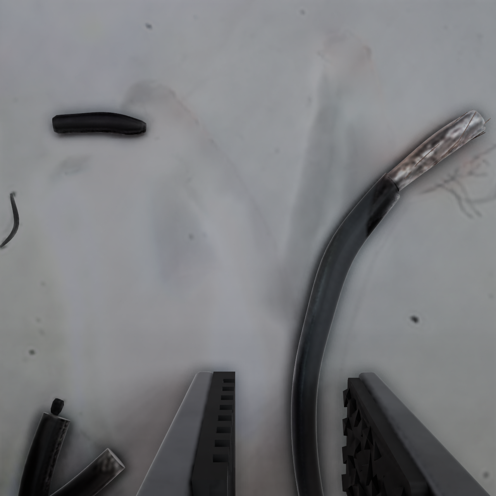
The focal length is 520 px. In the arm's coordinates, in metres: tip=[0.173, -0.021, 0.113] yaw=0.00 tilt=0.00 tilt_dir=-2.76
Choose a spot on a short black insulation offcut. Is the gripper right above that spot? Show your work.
Short black insulation offcut: pixel (123, 126)
Where the gripper would land: (281, 407)
Gap right in the picture ≈ -0.031 m
Gap up in the picture ≈ 0.058 m
Picture right, in the arm's axes = (cos(yaw), sin(yaw)) = (cos(0.00), sin(0.00)) = (1.000, 0.000)
Picture up, in the arm's axes = (-sin(yaw), cos(yaw)) = (0.000, 1.000)
Move = gap right * picture right + gap up * picture up = -0.031 * (1.000, 0.000) + 0.058 * (0.000, 1.000) = (-0.031, 0.058) m
New position = tip + move = (0.173, -0.021) + (-0.031, 0.058) = (0.142, 0.037) m
Distance to move = sqrt((-0.031)^2 + 0.058^2) = 0.066 m
Lined up (within 0.02 m)? 0.066 >= 0.02, so no
